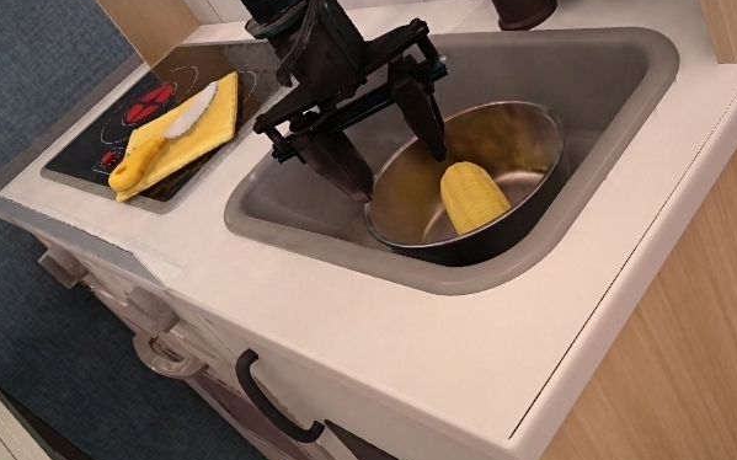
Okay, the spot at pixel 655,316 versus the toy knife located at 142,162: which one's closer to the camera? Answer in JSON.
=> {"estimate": "spot at pixel 655,316"}
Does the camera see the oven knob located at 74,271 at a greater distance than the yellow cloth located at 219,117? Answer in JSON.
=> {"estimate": true}
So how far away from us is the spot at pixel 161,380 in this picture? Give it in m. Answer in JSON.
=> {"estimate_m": 1.002}
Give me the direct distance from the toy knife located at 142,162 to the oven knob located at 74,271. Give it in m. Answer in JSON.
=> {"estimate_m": 0.187}
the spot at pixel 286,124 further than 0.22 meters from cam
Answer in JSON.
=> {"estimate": true}
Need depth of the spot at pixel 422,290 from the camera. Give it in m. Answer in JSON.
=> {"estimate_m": 0.343}
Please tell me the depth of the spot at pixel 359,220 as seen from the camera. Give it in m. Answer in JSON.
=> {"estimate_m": 0.527}
